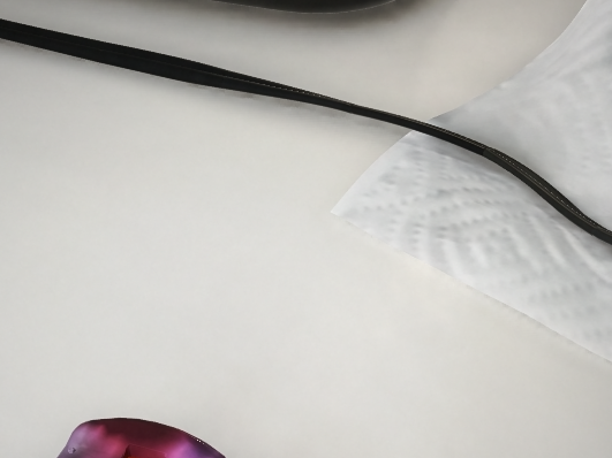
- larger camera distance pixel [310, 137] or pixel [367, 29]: pixel [367, 29]
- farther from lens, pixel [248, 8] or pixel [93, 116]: pixel [248, 8]
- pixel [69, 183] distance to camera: 10.9 inches
